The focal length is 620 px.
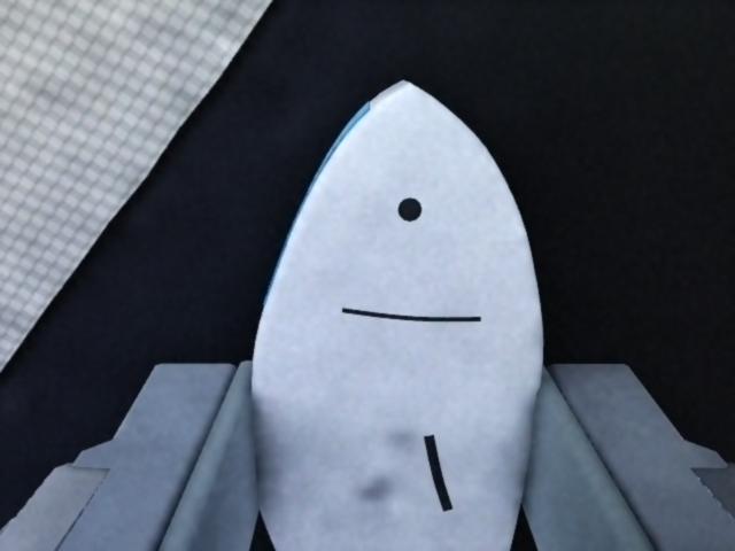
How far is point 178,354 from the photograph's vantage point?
4.03 inches

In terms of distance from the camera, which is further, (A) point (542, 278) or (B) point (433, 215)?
(A) point (542, 278)

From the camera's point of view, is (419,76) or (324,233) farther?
(419,76)

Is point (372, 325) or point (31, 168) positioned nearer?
point (372, 325)

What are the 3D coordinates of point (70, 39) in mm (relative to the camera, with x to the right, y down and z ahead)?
(-41, -33, 86)

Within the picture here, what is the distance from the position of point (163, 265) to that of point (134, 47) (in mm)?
32

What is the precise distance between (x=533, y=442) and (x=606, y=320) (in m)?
0.040

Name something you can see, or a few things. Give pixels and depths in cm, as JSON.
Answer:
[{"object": "white fish", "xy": [396, 218], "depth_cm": 6.0}]

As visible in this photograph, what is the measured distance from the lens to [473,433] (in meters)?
0.068

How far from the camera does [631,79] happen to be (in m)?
0.088

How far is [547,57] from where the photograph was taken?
3.45 inches

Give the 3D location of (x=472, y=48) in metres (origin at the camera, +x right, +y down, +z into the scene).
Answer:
(0.015, -0.032, 0.087)

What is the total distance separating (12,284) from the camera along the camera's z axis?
9.7 cm

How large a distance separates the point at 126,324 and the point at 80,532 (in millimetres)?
59

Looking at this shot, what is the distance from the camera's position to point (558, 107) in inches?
3.53

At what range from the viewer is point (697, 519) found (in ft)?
0.153

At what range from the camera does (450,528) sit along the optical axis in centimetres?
7.2
